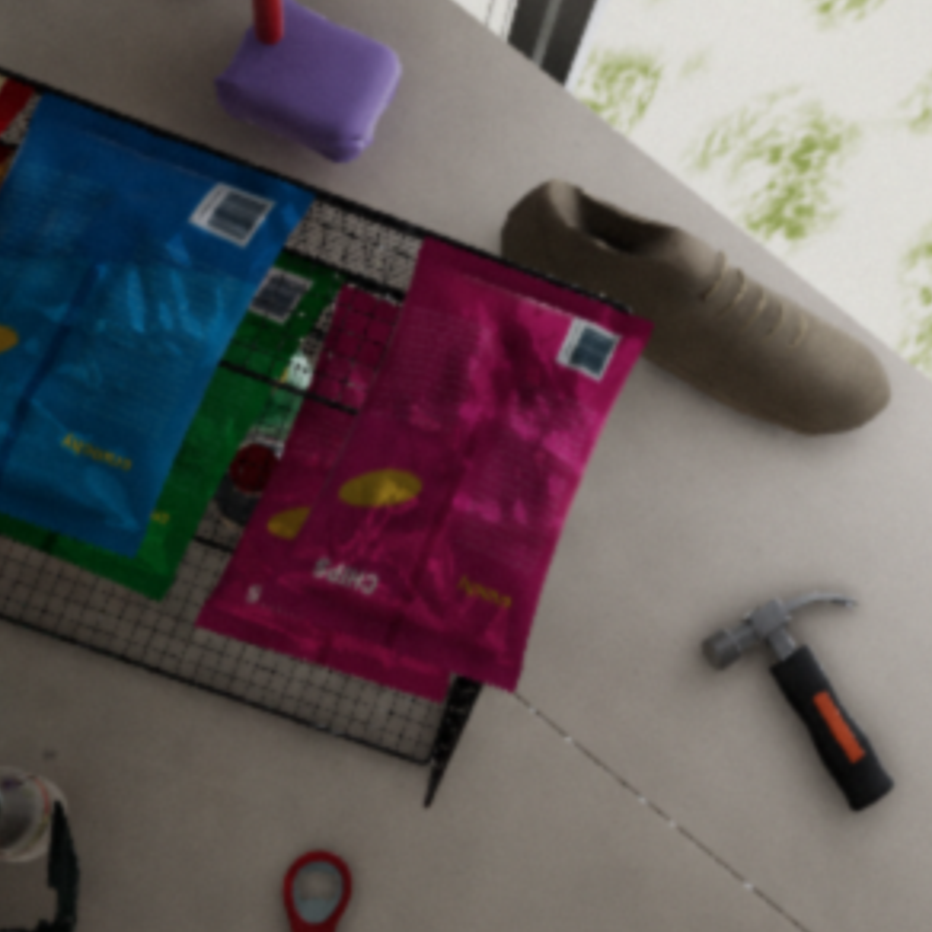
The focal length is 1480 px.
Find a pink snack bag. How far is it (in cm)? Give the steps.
Pixel: (480, 429)
Opposite edges: (385, 647), (528, 274)
Apparent span = sqrt((528 - 385)**2 + (647 - 274)**2) = 399 px
Real span ~ 20.7 cm
Distance = focal length * real span / apparent span = 1480 * 20.7 / 399 = 76.8 cm
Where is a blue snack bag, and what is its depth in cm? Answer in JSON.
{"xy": [122, 269], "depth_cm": 73.3}
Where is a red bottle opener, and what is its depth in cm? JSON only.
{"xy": [320, 924], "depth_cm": 101.5}
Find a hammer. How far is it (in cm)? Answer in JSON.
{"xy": [844, 745], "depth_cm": 110.1}
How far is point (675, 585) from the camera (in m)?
1.143
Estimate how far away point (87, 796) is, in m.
1.016
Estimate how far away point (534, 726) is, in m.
1.090
